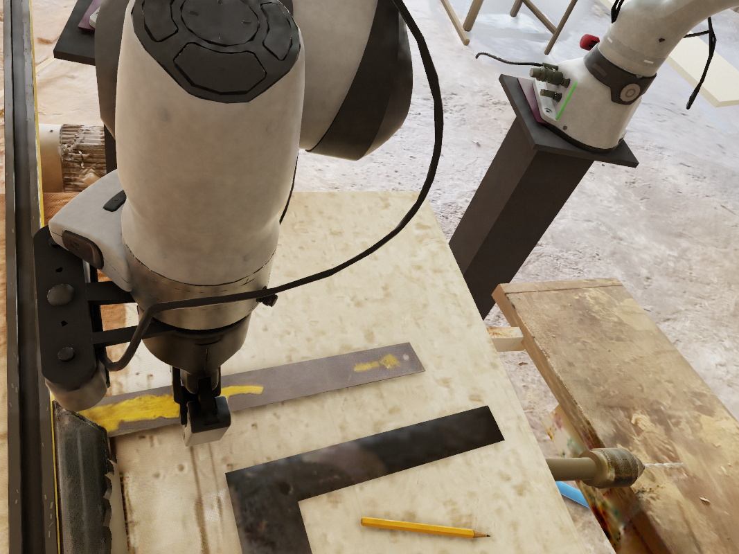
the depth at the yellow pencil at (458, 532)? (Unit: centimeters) 49.6
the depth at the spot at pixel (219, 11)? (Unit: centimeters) 24.1
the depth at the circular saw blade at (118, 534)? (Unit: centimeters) 40.8
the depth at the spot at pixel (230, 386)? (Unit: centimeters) 52.1
